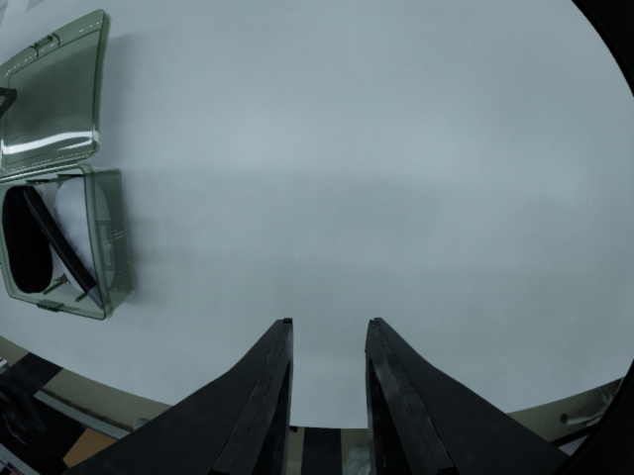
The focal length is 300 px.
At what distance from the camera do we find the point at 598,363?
240 millimetres

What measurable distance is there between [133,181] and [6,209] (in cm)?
14.5

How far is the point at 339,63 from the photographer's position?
0.603 feet

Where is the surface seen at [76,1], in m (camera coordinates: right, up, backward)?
(-0.249, 0.245, -0.163)

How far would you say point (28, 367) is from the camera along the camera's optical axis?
1.180 ft

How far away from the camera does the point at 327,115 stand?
0.633 ft

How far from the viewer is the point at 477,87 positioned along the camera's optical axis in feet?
0.600

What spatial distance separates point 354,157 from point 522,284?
0.184 meters

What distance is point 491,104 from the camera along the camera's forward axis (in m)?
0.185

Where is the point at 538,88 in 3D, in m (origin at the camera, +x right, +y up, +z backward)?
(0.186, 0.125, -0.178)

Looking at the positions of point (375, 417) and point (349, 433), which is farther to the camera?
point (349, 433)

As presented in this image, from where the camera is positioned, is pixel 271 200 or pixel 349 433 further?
pixel 349 433

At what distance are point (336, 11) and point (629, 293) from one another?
0.446m

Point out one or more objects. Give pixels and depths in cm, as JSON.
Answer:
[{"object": "black pen", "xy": [54, 236], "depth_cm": 16.8}]

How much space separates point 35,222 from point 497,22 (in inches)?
16.61

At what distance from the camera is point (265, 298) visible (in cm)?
22.4

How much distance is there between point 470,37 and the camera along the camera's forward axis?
173mm

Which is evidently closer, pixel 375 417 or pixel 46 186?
pixel 375 417
